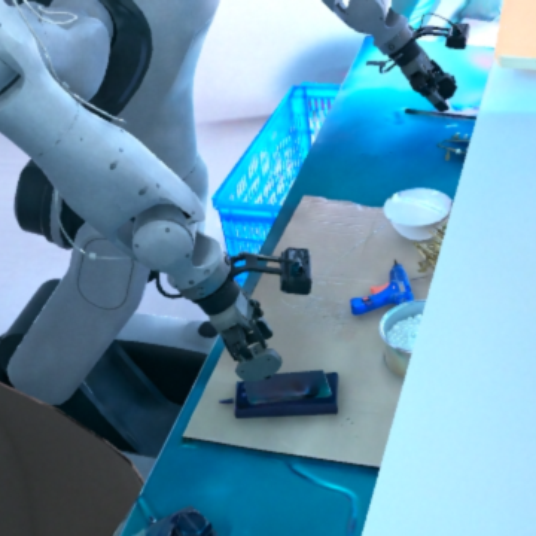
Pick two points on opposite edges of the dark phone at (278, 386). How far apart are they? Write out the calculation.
Physical size ≈ 11.9 cm
Opposite edges: (245, 390), (327, 382)
Apparent size = √((327 - 245)² + (390 - 382)²) = 82 px
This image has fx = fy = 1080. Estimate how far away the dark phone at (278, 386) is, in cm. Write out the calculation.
Depth = focal length × physical size / apparent size = 1080 × 11.9 / 82 = 156.7 cm
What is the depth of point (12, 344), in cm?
207.4
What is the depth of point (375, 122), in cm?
224.8
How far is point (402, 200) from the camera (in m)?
1.913
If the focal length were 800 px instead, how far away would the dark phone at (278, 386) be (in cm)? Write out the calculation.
Depth = focal length × physical size / apparent size = 800 × 11.9 / 82 = 116.1 cm
